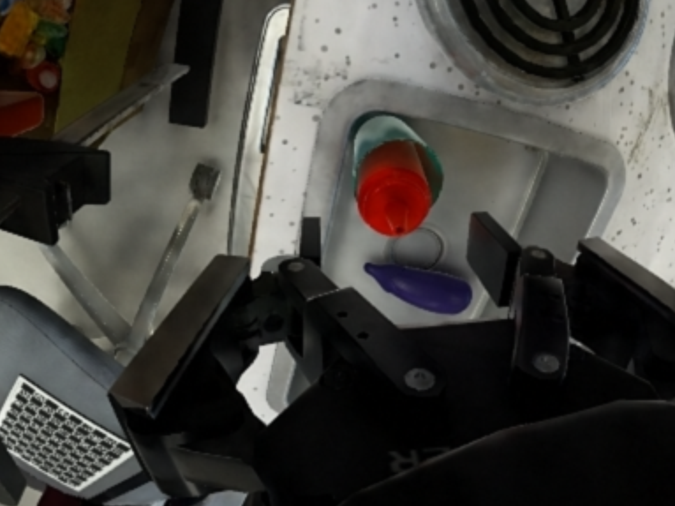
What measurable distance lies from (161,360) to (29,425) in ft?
2.25

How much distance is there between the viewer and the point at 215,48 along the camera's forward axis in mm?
657

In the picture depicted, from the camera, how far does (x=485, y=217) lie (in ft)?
0.51

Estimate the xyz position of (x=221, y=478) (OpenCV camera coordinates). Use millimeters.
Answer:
(-22, 44, 75)

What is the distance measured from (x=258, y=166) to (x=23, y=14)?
22.50 inches

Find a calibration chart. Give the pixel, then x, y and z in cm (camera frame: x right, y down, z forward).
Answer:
(34,424), at (-45.9, 28.2, 52.3)

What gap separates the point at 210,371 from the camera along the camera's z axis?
8.5 cm

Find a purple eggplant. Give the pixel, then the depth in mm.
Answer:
(425, 284), 310 mm

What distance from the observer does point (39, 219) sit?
0.12m

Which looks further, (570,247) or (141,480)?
(141,480)

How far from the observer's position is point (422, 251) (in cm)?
32.6

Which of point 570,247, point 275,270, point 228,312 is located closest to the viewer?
point 228,312

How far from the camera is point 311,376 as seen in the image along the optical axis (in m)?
0.12

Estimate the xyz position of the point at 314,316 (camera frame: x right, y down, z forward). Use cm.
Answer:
(-0.5, 1.5, 10.1)

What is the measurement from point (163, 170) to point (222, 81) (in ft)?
0.71

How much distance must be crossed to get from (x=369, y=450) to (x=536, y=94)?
18.2 cm

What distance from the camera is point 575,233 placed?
25.0cm

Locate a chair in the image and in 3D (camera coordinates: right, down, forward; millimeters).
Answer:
(46,357), at (-354, 140, 443)

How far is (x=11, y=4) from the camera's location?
0.49 meters

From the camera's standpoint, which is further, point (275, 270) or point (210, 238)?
point (210, 238)
